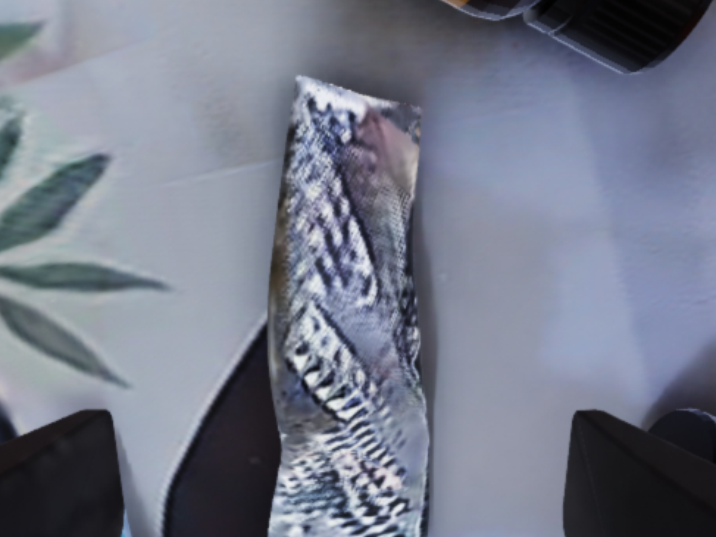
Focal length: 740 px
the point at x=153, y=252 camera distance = 116 millimetres
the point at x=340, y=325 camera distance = 102 millimetres
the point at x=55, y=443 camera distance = 63 millimetres
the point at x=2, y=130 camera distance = 108 millimetres
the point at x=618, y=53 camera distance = 86 millimetres
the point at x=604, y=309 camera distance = 120 millimetres
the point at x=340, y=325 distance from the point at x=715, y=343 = 65 millimetres
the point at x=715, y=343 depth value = 123 millimetres
